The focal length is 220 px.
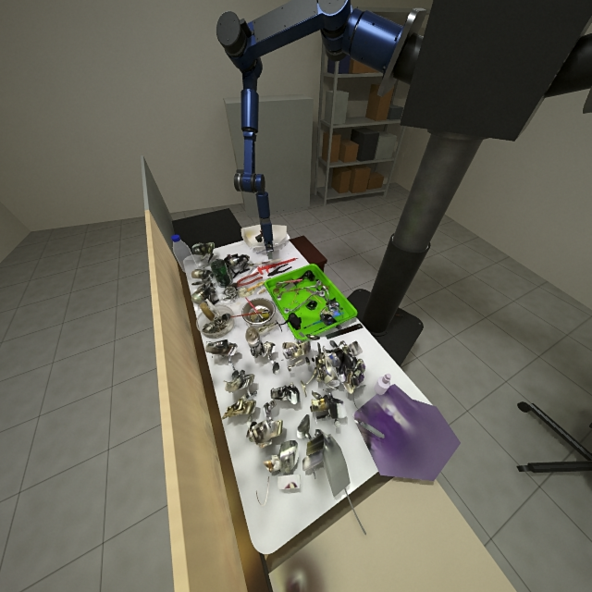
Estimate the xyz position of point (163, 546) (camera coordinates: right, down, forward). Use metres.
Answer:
(-0.608, 1.146, 0.999)

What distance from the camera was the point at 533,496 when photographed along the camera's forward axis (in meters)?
1.10

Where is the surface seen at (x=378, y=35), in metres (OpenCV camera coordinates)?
(0.223, -0.700, 0.587)

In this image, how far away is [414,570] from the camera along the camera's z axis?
512 mm

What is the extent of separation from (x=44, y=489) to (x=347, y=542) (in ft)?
5.25

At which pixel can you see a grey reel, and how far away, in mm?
[212,347], 726 mm

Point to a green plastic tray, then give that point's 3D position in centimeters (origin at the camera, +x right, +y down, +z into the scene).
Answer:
(303, 313), at (3.4, 7.5, 95.4)

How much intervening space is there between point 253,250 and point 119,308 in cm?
153.8

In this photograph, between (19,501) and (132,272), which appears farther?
(132,272)

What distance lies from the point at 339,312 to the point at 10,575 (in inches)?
71.99

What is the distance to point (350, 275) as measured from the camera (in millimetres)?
2214

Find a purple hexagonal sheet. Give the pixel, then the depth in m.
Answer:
(423, 452), 0.619 m

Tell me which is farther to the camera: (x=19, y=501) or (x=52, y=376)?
(x=52, y=376)

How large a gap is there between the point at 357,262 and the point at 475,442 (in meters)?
1.67

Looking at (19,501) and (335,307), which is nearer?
(335,307)

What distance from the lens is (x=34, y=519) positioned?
3.484 ft

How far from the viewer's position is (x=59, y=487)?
1.14 m

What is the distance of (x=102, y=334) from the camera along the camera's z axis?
1770 mm

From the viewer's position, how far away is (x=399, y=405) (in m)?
0.70

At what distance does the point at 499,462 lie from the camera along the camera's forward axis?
1192 mm

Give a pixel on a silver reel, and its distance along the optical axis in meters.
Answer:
[283,462], 0.573 meters

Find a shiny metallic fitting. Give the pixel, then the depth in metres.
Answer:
[358, 378], 0.653 metres
